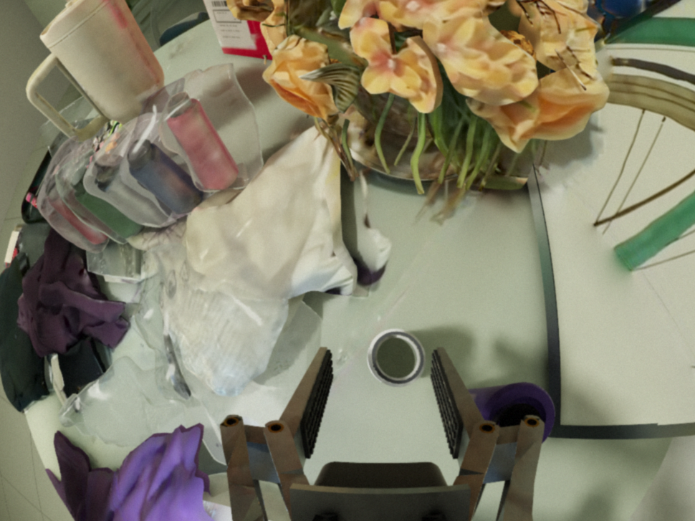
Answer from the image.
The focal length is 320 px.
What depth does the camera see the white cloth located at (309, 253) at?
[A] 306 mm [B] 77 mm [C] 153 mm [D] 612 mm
[A] 306 mm
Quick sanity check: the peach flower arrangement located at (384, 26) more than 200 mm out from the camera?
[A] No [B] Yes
[A] No
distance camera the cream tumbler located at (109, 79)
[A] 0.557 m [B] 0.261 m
[B] 0.261 m
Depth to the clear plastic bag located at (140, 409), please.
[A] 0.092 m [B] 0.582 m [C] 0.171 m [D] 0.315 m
[D] 0.315 m
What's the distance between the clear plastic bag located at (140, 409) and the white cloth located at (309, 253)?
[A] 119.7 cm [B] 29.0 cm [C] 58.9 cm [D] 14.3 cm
[B] 29.0 cm
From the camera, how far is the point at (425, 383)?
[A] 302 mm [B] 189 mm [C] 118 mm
[A] 302 mm
